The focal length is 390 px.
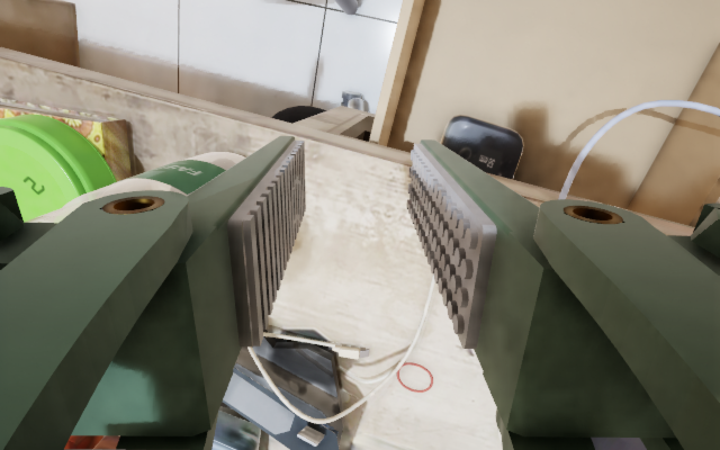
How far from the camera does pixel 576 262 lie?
1.40 inches

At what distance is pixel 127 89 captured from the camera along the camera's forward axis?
0.964 feet

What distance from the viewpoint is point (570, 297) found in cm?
4.2

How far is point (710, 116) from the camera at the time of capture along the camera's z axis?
31.9 centimetres

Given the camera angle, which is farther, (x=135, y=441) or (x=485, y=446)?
(x=485, y=446)

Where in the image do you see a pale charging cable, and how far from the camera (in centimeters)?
[700,106], 25.3 centimeters

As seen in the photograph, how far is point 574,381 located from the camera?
0.046 m

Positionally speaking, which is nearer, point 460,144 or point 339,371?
point 339,371

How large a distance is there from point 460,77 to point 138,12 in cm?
109.4

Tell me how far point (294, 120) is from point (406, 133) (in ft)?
1.336

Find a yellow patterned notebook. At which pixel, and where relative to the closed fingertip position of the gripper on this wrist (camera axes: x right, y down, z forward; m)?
(107,129), offset (-0.181, -0.054, 0.162)

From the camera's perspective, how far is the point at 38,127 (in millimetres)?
259

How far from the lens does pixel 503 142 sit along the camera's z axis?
36.8cm

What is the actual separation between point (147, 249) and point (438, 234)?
0.061 metres

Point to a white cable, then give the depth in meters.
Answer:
[423,317], 0.308 meters

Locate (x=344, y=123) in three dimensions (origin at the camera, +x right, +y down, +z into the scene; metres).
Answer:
(-0.014, -0.095, 0.364)

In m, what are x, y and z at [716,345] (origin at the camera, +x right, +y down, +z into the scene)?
(0.021, 0.007, 0.023)

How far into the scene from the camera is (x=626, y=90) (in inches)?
14.22

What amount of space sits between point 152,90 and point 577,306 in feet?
1.137

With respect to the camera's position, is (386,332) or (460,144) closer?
(386,332)
